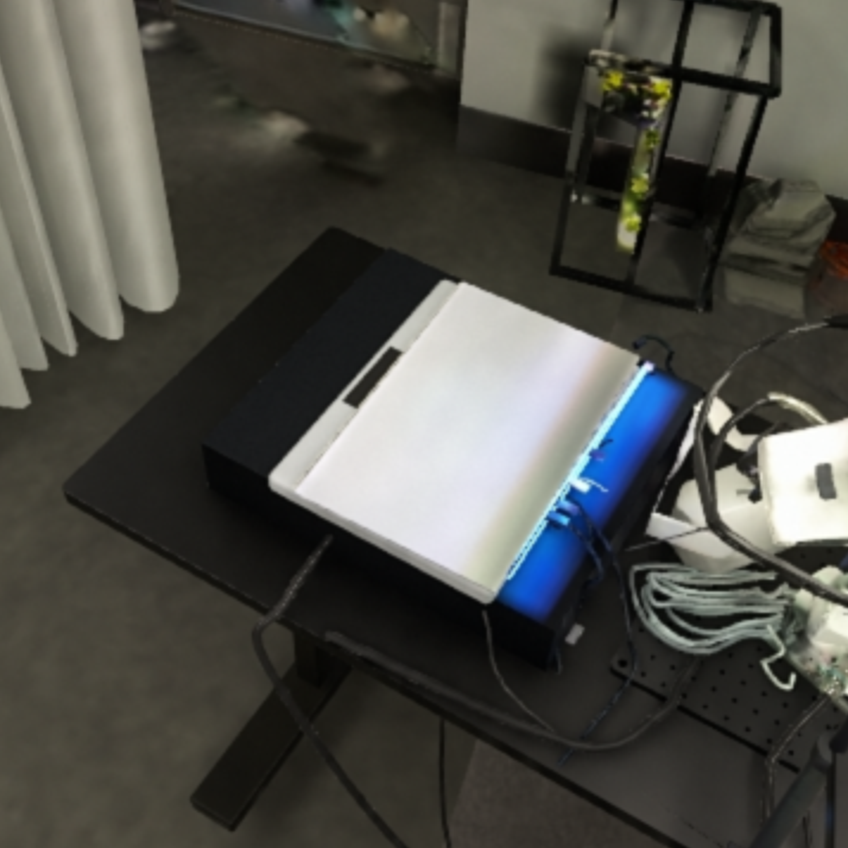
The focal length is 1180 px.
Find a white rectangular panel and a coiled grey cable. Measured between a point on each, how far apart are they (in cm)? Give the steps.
White rectangular panel: at (450, 492), depth ≈ 131.9 cm
Coiled grey cable: at (701, 602), depth ≈ 136.0 cm
Gap in the image plane ≈ 31.8 cm
Depth gap = 136.0 − 131.9 = 4.1 cm
Total distance = √(gap in the image plane² + depth gap²) = √(31.8² + 4.1²) = 32.1 cm
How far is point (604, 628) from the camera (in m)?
1.381
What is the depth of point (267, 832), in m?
2.022
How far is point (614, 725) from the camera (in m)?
1.303
